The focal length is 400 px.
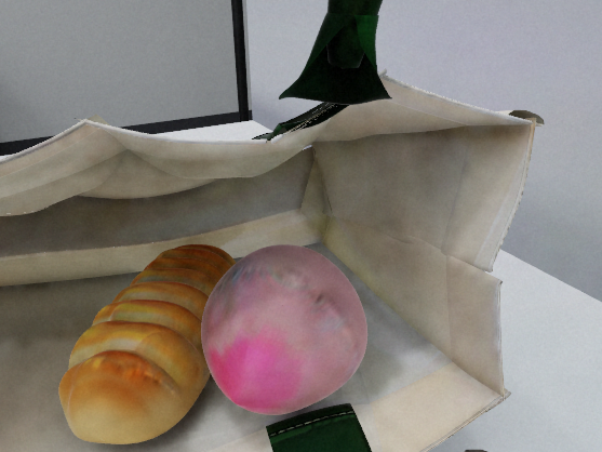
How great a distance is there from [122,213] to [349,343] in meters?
0.23

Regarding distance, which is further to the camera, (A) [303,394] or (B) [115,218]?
(B) [115,218]

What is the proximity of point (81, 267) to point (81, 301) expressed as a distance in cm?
2.8

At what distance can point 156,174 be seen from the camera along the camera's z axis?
27.4 cm

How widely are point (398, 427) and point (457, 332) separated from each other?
0.159 feet

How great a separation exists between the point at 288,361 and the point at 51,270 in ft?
0.79

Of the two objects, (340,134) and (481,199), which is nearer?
(481,199)

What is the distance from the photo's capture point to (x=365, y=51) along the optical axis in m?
0.10

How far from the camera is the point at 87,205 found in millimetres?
311

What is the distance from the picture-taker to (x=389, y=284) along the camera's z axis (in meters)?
0.24

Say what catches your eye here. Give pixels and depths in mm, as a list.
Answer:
- long brown bread (165, 303): 201 mm
- pink round food (284, 304): 153 mm

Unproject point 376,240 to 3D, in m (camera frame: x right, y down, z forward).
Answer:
(0.046, 0.009, 0.247)

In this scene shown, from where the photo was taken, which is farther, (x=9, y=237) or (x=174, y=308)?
(x=9, y=237)

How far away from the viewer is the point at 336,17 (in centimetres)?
10.0

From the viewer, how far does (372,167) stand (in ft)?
0.82

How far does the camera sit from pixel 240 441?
0.556 ft

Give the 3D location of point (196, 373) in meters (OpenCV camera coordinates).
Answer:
(-0.050, 0.070, 0.184)

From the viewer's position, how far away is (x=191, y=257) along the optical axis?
0.26 m
